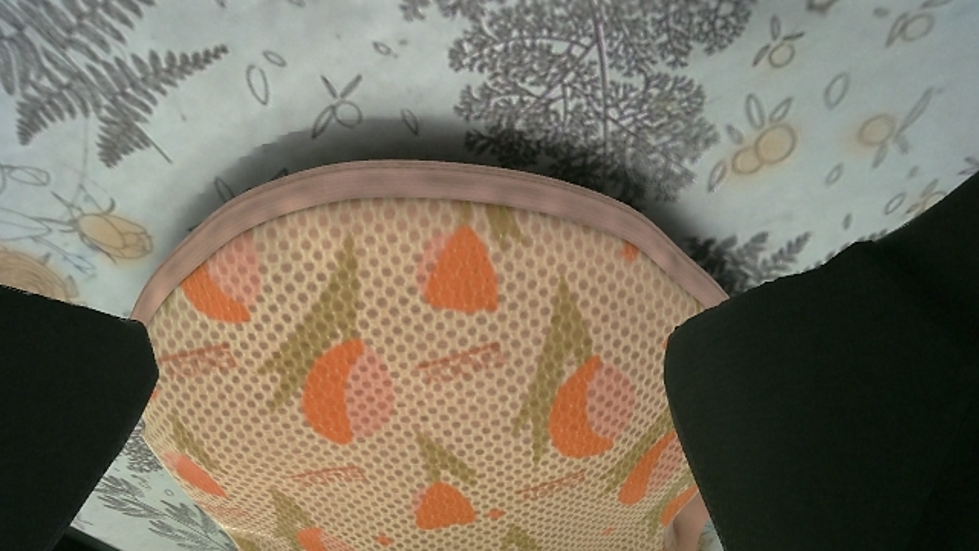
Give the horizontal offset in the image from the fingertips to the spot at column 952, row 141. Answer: About 5.1 inches to the right.
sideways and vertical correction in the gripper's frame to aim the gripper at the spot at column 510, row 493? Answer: It's 0.8 inches to the right and 3.8 inches down in the gripper's frame.
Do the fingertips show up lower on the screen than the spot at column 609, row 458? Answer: No.
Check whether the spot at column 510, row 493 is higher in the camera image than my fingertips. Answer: No.
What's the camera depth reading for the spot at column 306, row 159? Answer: Around 7.0 inches.
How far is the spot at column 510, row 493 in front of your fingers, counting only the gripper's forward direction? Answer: Close to 1.9 inches.
